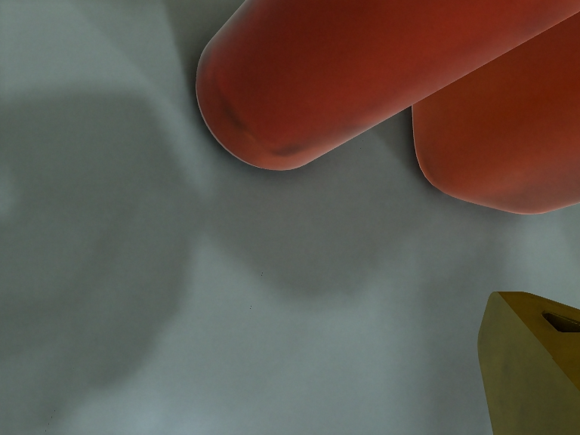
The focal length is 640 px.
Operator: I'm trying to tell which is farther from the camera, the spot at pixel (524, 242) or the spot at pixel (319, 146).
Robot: spot at pixel (524, 242)
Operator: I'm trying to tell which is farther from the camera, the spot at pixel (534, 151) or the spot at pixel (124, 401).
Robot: spot at pixel (534, 151)
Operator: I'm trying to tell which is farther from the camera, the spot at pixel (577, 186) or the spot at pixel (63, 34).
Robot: spot at pixel (577, 186)
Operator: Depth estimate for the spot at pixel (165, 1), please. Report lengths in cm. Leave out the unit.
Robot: 21.5
